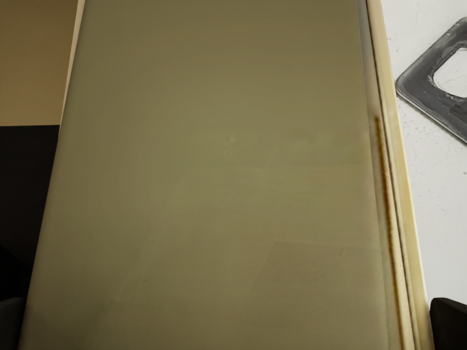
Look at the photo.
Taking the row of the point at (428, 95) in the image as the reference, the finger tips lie below it.
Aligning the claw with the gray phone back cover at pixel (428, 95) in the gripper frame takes 110mm to the right and 10mm up.
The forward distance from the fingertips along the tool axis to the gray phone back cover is 202mm.
